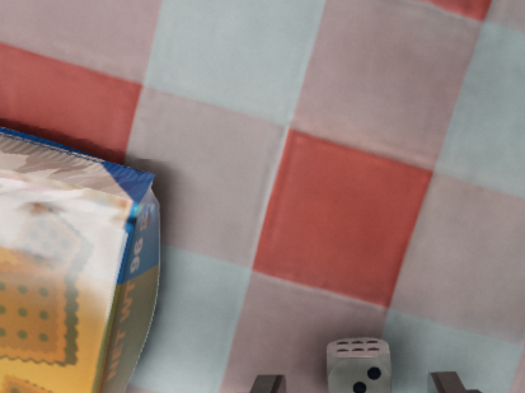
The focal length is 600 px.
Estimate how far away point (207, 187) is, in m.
0.164
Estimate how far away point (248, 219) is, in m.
0.166
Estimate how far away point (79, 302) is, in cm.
14.5
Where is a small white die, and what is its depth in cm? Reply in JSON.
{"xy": [361, 378], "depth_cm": 15.5}
